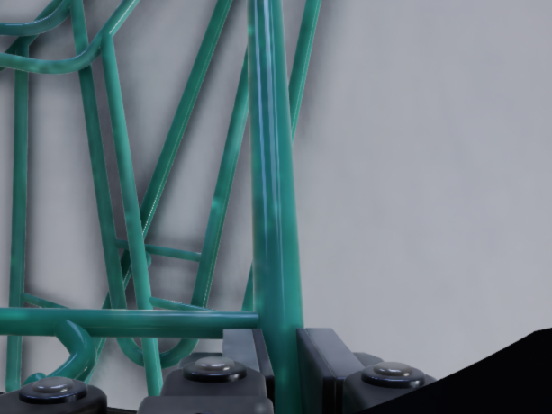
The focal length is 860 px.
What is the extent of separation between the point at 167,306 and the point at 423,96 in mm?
181

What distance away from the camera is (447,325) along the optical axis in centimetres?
44.2

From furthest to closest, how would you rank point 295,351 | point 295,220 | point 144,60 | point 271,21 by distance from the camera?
point 144,60
point 271,21
point 295,220
point 295,351

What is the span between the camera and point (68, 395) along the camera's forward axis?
0.09 metres

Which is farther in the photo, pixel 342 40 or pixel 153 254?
pixel 342 40

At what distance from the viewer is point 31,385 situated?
9.5 centimetres

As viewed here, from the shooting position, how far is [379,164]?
47.4 cm

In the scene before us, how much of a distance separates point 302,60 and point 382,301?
0.14 meters

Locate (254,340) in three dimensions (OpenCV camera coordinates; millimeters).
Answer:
(-3, 21, 134)

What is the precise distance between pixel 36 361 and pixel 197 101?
0.572 ft

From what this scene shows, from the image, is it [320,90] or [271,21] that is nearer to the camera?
[271,21]

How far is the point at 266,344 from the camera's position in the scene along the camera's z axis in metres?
0.14

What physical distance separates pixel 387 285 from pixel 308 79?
12.8 cm

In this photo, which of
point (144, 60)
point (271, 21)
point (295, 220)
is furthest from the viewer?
point (144, 60)

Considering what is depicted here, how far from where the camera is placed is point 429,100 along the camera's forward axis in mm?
480

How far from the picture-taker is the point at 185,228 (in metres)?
0.48

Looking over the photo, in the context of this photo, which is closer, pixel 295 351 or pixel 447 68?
pixel 295 351

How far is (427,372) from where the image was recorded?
436 mm

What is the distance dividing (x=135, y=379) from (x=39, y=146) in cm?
15.4

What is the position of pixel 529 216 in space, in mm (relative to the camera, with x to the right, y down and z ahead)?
(129, 5, 453)

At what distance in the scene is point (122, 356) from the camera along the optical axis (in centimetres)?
46.2

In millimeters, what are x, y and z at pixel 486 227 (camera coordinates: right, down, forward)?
(108, 11, 454)

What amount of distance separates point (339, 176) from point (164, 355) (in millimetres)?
135
